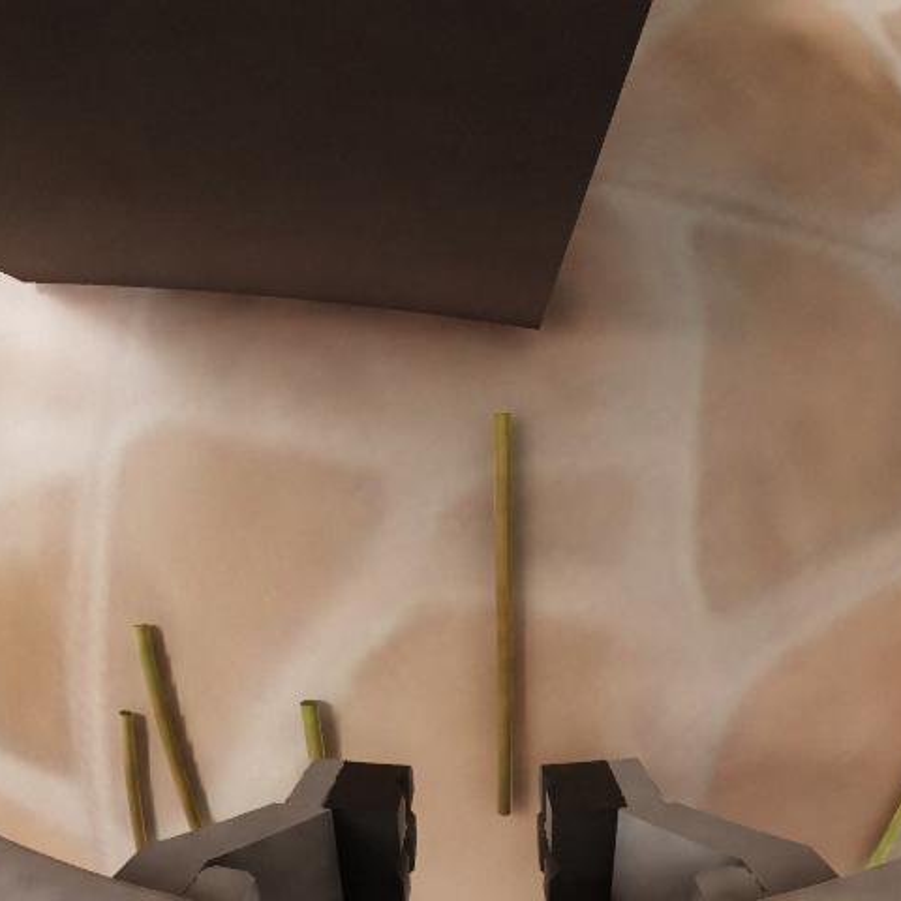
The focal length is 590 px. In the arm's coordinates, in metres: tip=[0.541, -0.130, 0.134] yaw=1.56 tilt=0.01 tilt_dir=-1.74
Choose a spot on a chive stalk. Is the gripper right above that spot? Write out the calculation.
Chive stalk: at (890, 832)
Where the gripper would land: (478, 712)
Offset right in the picture ≈ 0.113 m
Offset up in the picture ≈ -0.051 m
Picture right, in the arm's axes = (cos(yaw), sin(yaw)) = (cos(1.56), sin(1.56)) = (0.011, 1.000)
Picture up, in the arm's axes = (-sin(yaw), cos(yaw)) = (-1.000, 0.011)
Move = offset right · picture right + offset up · picture up = 0.113 · (0.011, 1.000) + (-0.051) · (-1.000, 0.011) = (0.052, 0.112) m
Target = tip + move = (0.541, -0.130) + (0.052, 0.112) = (0.593, -0.018) m
Length of the move = √(0.052² + 0.112²) = 0.123 m
Lined up (within 0.02 m)? 0.123 ≥ 0.02, so no
